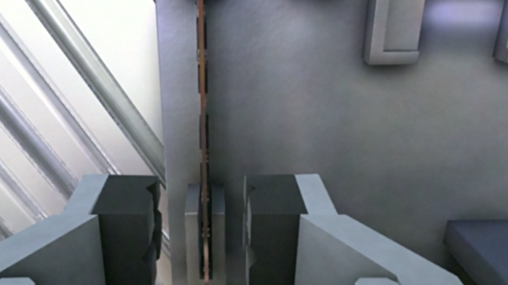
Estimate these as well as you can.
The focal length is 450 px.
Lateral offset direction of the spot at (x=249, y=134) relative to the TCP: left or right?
Right!
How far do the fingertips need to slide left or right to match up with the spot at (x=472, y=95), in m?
0.100m to the right, more or less.
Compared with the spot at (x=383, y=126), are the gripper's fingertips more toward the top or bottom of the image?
The gripper's fingertips are nearer the bottom of the image than the spot at (x=383, y=126).
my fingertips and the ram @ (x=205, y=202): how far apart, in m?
Estimated at 0.058m.
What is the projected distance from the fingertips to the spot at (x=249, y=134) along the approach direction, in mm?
79mm more.
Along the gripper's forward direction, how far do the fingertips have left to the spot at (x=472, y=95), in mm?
80mm ahead.
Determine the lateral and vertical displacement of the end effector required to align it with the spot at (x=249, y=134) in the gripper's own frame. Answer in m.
The gripper should go 0.016m to the right and 0.018m down.
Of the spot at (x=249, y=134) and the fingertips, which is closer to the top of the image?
The spot at (x=249, y=134) is closer to the top edge than the fingertips.
